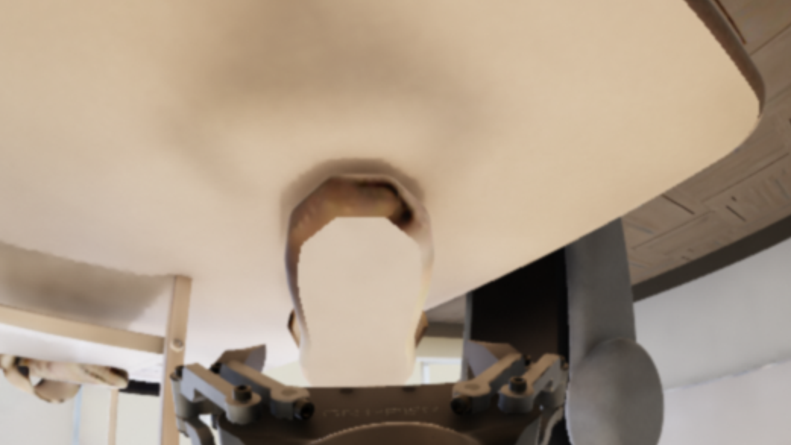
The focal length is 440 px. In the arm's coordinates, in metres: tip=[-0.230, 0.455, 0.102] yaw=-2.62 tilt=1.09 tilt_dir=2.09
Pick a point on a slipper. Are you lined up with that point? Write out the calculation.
Slipper: pixel (383, 261)
Where the gripper would land if lowered straight down: (362, 270)
Offset right in the picture: about 0.012 m
Offset up in the picture: about 0.008 m
Picture right, in the arm's axes = (cos(yaw), sin(yaw)) = (cos(-2.62), sin(-2.62)) = (-0.867, -0.498)
Picture up, in the arm's axes = (-sin(yaw), cos(yaw)) = (0.498, -0.867)
Move = offset right * picture right + offset up * picture up = 0.012 * (-0.867, -0.498) + 0.008 * (0.498, -0.867) = (-0.006, -0.013) m
Goal = tip + move = (-0.230, 0.455) + (-0.006, -0.013) = (-0.236, 0.442) m
Distance to move = sqrt((-0.006)^2 + (-0.013)^2) = 0.014 m
Lined up (within 0.02 m)? 0.014 < 0.02, so yes
